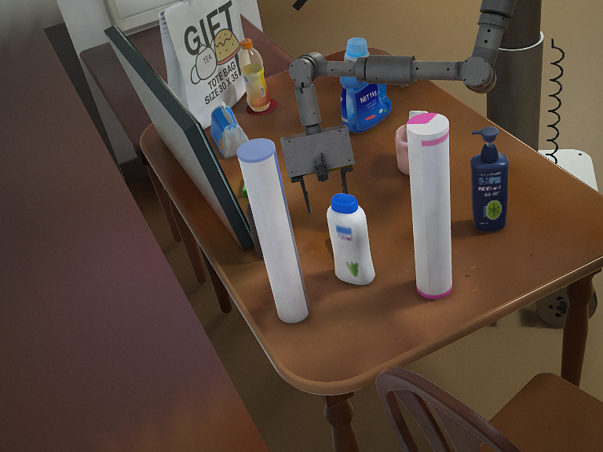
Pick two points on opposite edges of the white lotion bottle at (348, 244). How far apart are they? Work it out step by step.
Physical size ≈ 7.5 cm
Edges: (333, 247), (368, 242)
Size in pixels = √((368 - 333)² + (247 - 242)²) = 35 px
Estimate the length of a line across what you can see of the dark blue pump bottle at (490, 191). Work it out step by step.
Physical size ≈ 7.5 cm
Edges: (471, 191), (507, 191)
Size in pixels = 507 - 471 = 36 px
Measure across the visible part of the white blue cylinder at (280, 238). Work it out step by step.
Physical size ≈ 6.4 cm
Edges: (260, 244), (293, 236)
Size in pixels = √((293 - 260)² + (244 - 236)²) = 34 px
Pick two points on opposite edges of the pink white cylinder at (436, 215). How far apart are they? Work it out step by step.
Physical size ≈ 7.0 cm
Edges: (412, 216), (450, 215)
Size in pixels = √((450 - 412)² + (216 - 215)²) = 38 px
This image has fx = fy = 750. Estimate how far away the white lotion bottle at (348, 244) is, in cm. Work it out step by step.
Depth = focal length × physical size / size in pixels = 750 × 7.5 / 35 = 160.7 cm
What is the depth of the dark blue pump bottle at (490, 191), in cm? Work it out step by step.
Depth = focal length × physical size / size in pixels = 750 × 7.5 / 36 = 156.2 cm
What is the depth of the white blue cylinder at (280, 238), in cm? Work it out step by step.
Depth = focal length × physical size / size in pixels = 750 × 6.4 / 34 = 141.2 cm
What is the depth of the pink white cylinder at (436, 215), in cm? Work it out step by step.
Depth = focal length × physical size / size in pixels = 750 × 7.0 / 38 = 138.2 cm
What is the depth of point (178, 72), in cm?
204.8
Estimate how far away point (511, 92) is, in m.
2.146
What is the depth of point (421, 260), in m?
1.445
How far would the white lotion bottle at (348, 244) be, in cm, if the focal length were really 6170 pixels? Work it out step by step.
Depth = focal length × physical size / size in pixels = 6170 × 7.5 / 35 = 1322.1 cm
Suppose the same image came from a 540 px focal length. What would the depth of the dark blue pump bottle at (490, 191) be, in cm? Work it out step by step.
Depth = focal length × physical size / size in pixels = 540 × 7.5 / 36 = 112.5 cm
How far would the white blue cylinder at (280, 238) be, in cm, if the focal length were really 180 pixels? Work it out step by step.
Depth = focal length × physical size / size in pixels = 180 × 6.4 / 34 = 33.9 cm
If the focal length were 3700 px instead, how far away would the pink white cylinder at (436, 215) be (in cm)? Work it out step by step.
Depth = focal length × physical size / size in pixels = 3700 × 7.0 / 38 = 681.6 cm
